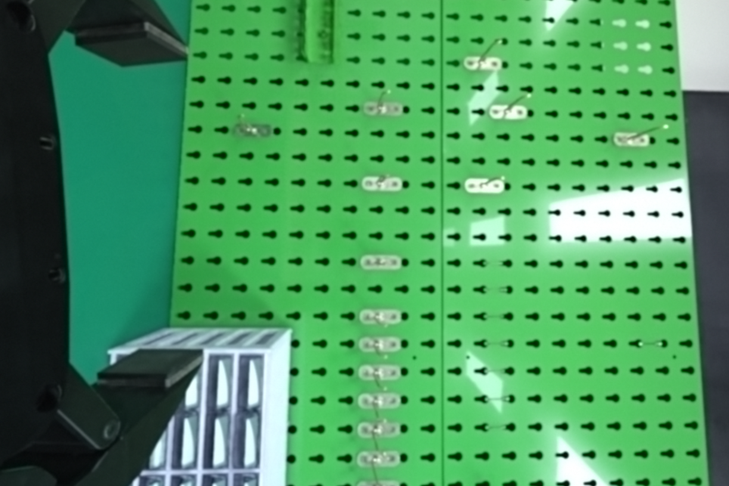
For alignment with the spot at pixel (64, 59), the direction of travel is left.
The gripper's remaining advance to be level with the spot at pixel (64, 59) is 0.256 m.
